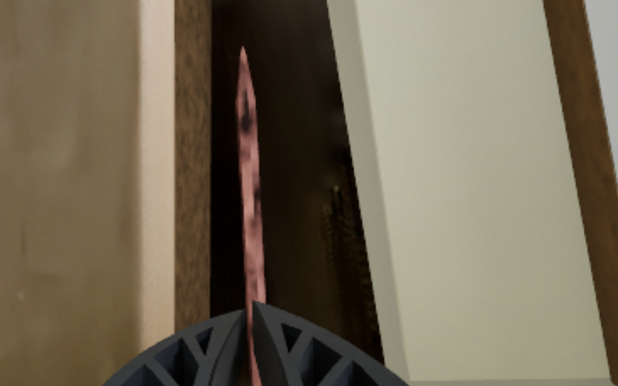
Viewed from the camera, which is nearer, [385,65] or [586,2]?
[586,2]

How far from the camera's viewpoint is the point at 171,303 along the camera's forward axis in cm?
11.9

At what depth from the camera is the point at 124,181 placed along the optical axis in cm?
9.8

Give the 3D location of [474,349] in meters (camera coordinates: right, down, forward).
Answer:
(0.039, 0.039, 0.116)

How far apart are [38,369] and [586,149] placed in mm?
149

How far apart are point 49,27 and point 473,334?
0.136 m

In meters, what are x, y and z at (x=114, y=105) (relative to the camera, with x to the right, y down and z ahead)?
(-0.051, -0.023, 0.097)

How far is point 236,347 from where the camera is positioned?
0.336 ft

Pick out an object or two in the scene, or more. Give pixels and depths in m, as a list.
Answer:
- pink pencil (244, 170): 0.140 m
- large cream board (422, 31): 0.109 m

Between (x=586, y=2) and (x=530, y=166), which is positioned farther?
(x=530, y=166)

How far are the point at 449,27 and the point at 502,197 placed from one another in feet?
0.144

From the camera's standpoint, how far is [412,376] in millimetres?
119

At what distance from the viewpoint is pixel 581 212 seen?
0.109 m

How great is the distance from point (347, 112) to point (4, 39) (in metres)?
0.102

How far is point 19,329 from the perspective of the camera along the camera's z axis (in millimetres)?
107

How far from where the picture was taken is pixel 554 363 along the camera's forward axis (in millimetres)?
115

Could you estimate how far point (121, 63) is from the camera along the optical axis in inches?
3.75
